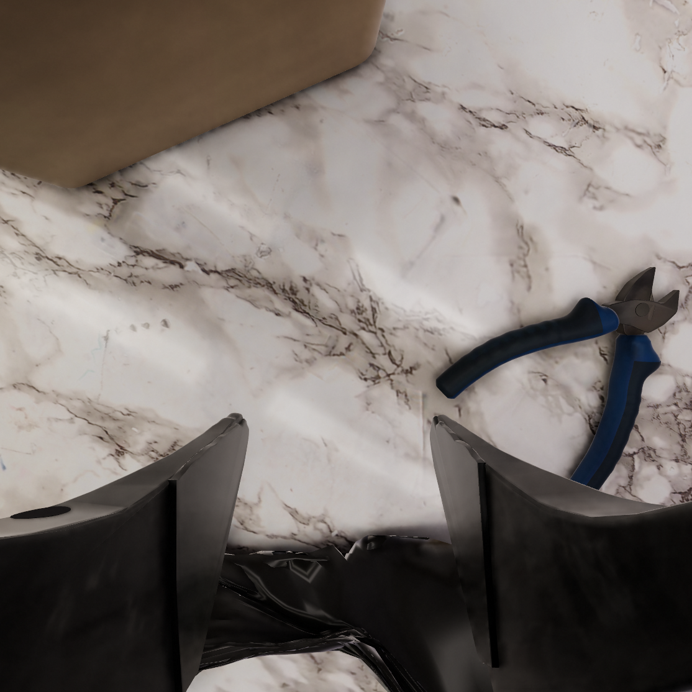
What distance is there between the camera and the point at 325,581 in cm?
23.3

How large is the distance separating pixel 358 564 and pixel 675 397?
0.757ft

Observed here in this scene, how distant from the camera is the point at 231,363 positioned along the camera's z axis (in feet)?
0.806

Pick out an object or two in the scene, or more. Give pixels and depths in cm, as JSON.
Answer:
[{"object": "blue handled pliers", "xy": [627, 389], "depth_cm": 23.3}]

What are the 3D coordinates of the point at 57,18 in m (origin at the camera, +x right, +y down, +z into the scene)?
(-0.085, -0.097, 0.120)

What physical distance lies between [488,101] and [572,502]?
0.771ft

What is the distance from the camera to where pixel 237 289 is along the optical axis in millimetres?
239

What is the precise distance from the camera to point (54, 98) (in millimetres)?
151

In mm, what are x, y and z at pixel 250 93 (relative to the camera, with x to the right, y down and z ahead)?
(-48, -127, 202)

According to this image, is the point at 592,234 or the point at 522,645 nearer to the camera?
the point at 522,645

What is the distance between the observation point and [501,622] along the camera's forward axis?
0.090 meters

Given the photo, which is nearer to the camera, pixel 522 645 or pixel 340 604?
pixel 522 645

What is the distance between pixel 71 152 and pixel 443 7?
209 mm

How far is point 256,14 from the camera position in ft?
0.493

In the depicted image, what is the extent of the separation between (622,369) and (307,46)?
0.803 feet

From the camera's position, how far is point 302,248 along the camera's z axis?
9.31 inches

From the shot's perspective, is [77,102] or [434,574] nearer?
[77,102]

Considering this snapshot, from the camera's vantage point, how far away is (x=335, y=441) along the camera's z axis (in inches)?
9.98
